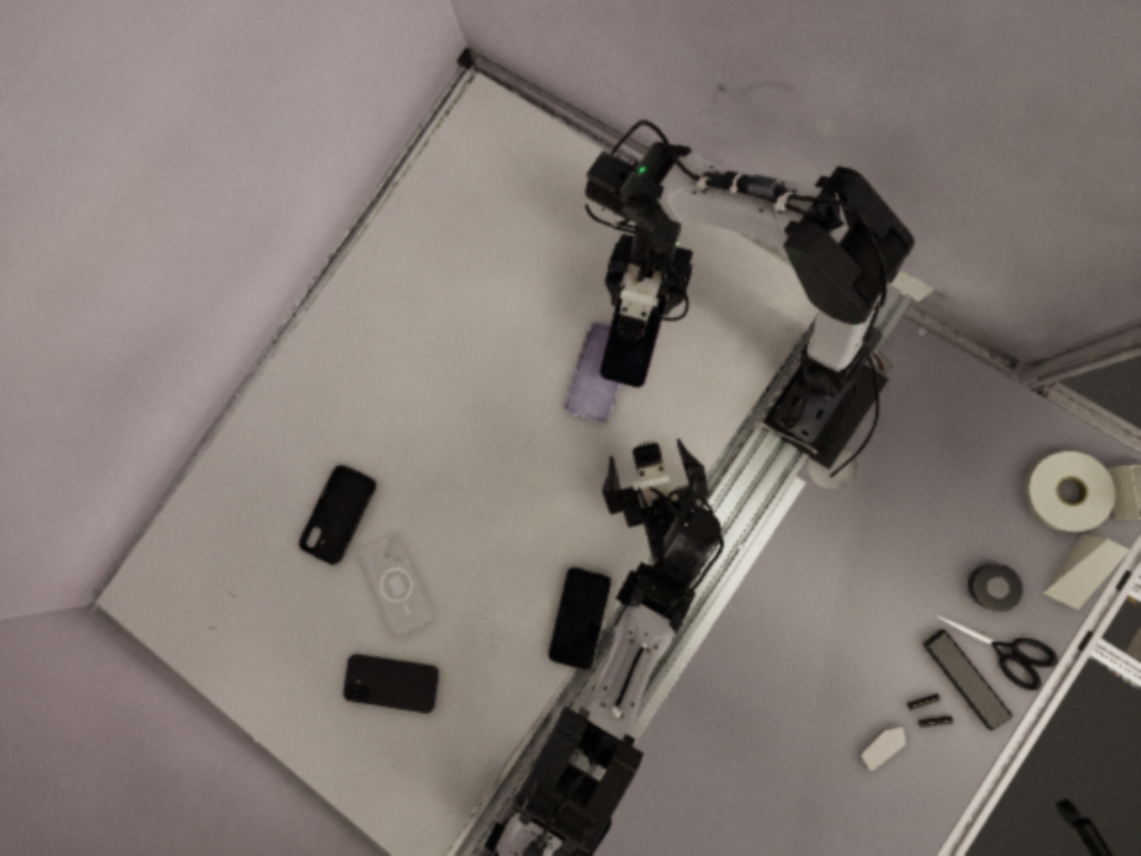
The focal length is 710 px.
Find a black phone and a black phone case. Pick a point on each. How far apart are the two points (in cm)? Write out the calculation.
Black phone: pixel (421, 685), depth ≈ 109.0 cm
Black phone case: pixel (339, 510), depth ≈ 114.0 cm
Gap across the image ≈ 30.0 cm
Depth gap = 114.0 - 109.0 = 5.0 cm
Straight-line distance = √(gap across the image² + depth gap²) = √(30.0² + 5.0²) = 30.4 cm
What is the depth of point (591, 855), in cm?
105.9
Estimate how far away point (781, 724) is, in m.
1.023
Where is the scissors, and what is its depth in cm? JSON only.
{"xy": [1020, 658], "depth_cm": 99.0}
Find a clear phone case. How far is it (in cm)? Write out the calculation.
Location: (387, 573)
Edges: (376, 540), (413, 629)
Size in the image = √((413 - 376)² + (629 - 540)²) = 96 px
Physical size ≈ 15.2 cm
Depth = focal length × physical size / size in the image = 710 × 15.2 / 96 = 112.4 cm
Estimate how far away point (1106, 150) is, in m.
0.652
